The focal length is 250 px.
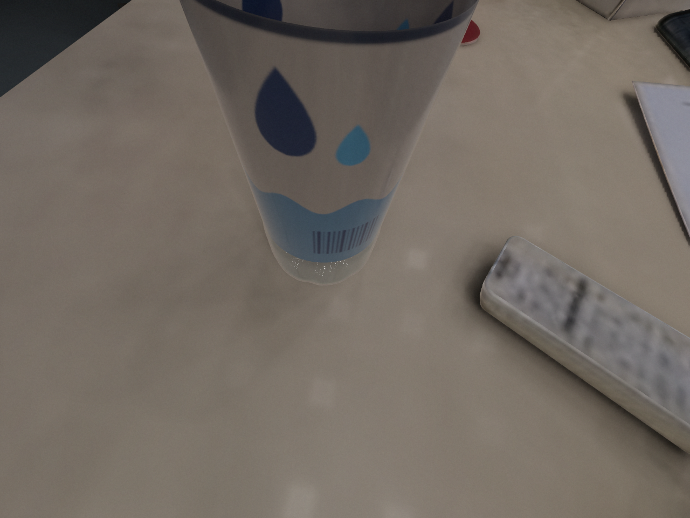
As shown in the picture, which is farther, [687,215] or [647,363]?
[687,215]

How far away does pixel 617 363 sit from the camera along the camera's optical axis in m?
0.121

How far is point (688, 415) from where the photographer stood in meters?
0.113

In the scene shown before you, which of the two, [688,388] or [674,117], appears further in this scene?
[674,117]

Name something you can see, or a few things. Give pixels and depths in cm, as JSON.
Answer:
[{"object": "long white block", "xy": [598, 355], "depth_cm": 12.2}]

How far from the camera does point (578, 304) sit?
134 mm

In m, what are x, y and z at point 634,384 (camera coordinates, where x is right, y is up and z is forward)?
(0.137, -0.059, 0.117)

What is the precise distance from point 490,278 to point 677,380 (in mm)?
95

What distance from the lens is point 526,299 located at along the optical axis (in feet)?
0.434

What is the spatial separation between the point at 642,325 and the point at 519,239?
72 mm

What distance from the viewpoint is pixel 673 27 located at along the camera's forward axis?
35.0 centimetres

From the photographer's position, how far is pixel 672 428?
0.117 m

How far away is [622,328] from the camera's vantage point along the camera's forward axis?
129 millimetres

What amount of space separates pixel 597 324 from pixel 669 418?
46mm

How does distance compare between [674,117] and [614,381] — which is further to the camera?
[674,117]

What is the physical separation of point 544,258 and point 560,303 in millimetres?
27

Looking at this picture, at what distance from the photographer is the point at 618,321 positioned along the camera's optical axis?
0.131m

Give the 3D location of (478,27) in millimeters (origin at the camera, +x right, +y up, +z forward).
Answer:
(172, 297, 317)
